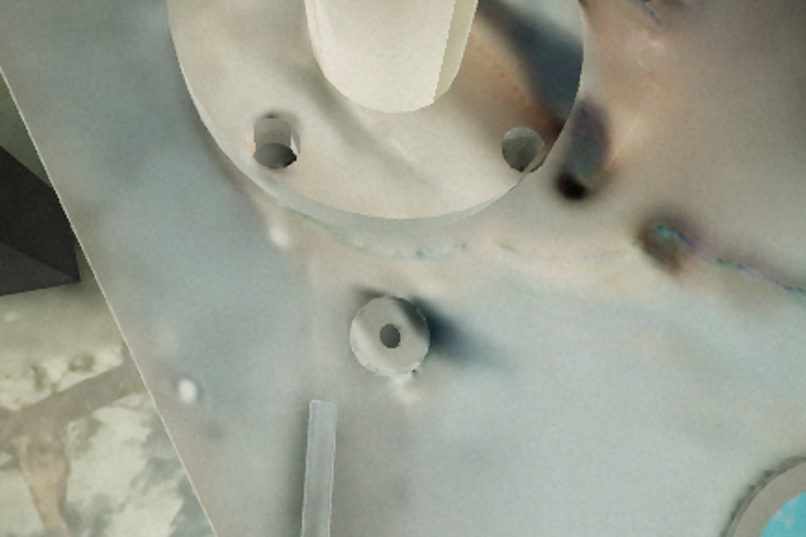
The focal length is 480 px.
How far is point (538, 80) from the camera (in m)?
0.12
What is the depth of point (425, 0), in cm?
8.0
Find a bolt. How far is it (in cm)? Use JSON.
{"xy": [319, 463], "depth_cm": 10.3}
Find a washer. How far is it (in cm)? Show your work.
Position in the image: (378, 362)
Opposite edges: (390, 296), (390, 377)
Span in the image = 377 - 296 = 81 px
Actual span ≈ 1.9 cm
Depth = focal length * actual span / span in the image = 480 * 1.9 / 81 = 11.3 cm
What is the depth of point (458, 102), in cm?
11.2
